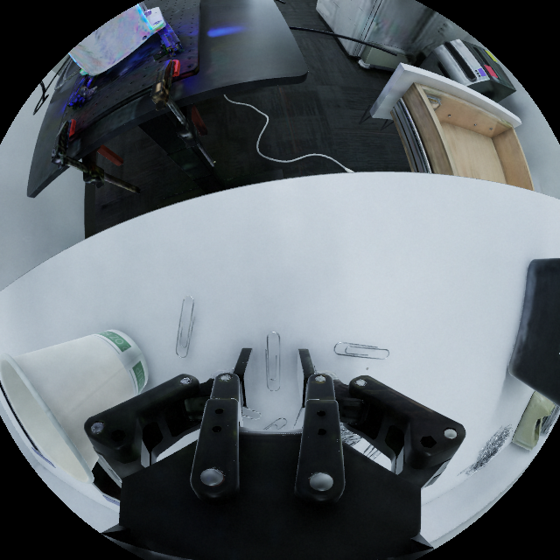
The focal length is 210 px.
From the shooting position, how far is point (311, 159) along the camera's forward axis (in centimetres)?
93.9

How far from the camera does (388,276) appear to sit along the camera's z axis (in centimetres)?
14.0

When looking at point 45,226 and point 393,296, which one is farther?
point 45,226

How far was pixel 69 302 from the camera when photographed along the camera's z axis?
0.137m

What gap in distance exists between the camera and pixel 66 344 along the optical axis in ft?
0.276

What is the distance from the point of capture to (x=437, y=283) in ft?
0.465

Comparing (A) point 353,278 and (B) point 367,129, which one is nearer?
(A) point 353,278

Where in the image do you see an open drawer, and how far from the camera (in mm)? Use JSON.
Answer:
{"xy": [440, 117], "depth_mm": 261}

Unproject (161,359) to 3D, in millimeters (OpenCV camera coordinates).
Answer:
(-93, 62, 143)

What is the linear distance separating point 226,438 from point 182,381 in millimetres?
45

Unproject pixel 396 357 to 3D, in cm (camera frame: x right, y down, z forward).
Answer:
(9.4, 6.2, 14.7)

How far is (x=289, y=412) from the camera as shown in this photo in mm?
149

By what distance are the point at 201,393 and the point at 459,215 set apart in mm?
230

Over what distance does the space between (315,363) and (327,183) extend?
127mm

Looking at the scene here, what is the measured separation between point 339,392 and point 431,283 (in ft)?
0.391

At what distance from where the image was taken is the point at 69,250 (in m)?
0.132

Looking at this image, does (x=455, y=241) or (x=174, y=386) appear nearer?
(x=174, y=386)

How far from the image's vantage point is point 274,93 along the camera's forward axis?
0.891m
